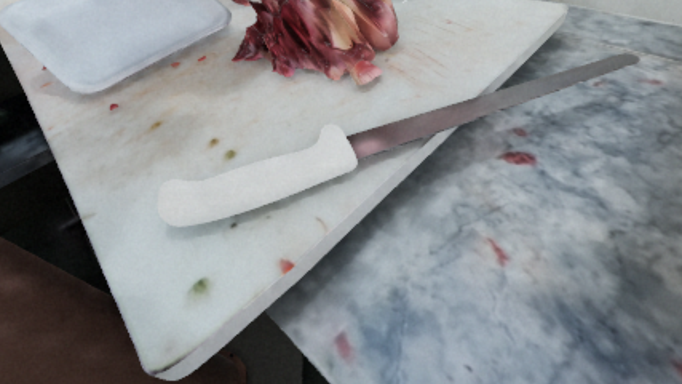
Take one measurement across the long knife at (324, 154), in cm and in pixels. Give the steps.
Physical size ≈ 35.5 cm
Endpoints: (160, 212), (574, 67)
Size in the image = sqrt((574 - 160)^2 + (212 - 67)^2) = 439 px
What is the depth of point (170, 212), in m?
0.199
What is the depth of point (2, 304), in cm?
37.3
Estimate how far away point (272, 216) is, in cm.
21.4
